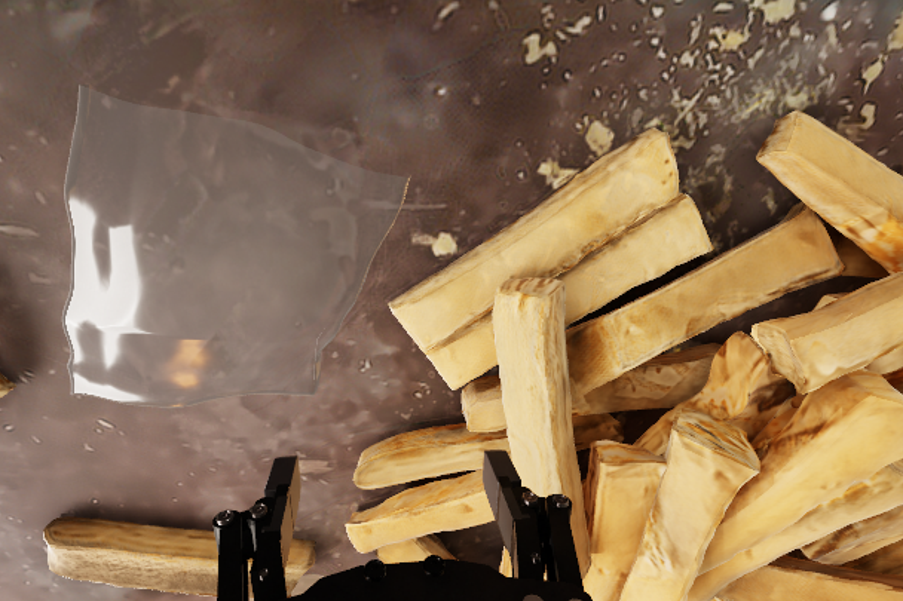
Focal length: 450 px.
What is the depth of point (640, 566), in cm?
27.3
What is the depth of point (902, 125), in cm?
27.0
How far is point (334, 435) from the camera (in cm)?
32.3
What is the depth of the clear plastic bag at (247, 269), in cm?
22.2
